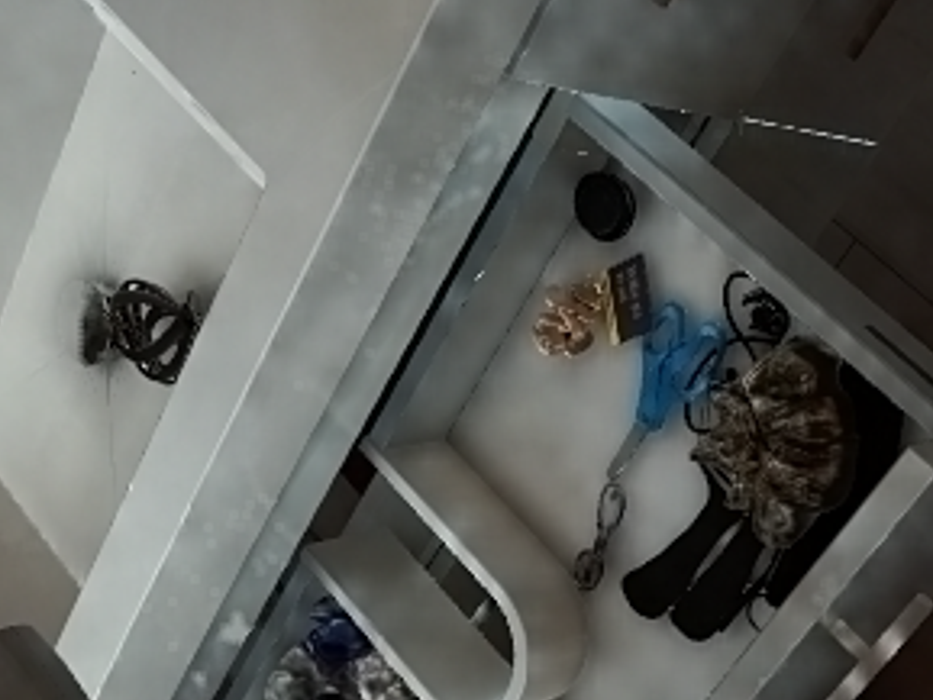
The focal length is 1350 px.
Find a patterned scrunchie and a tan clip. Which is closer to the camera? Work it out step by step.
Patterned scrunchie: at (779, 420), depth ≈ 77.5 cm
Tan clip: at (556, 333), depth ≈ 88.5 cm
Comparison: 77.5 < 88.5
Closer to the camera: patterned scrunchie
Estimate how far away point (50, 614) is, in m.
1.060
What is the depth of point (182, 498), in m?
0.784
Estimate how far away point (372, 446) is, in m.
0.954
